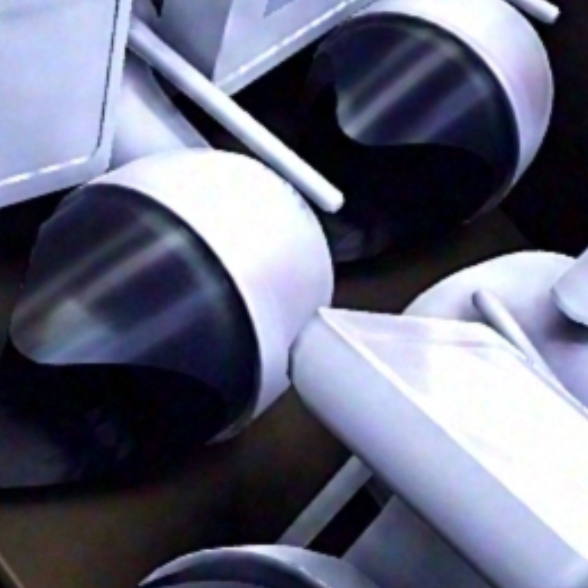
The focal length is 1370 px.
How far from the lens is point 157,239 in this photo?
49.7 centimetres

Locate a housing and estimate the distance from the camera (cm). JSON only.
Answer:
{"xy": [194, 232], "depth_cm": 50.1}

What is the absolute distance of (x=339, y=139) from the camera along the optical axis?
663 millimetres

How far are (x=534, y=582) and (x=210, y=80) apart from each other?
0.294 m

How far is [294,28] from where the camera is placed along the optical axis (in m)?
0.621

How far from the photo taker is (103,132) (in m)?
0.535

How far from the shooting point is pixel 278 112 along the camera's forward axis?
29.05 inches

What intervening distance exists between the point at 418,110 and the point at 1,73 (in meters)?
0.198

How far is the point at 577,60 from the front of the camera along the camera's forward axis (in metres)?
0.688

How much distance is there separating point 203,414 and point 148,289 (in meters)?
0.057

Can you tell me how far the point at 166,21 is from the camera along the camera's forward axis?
58.6 centimetres

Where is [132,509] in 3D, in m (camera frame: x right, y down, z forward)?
(-0.066, 0.087, 0.559)

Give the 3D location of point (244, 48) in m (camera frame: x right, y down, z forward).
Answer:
(-0.022, -0.107, 0.590)

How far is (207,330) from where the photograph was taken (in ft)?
1.619
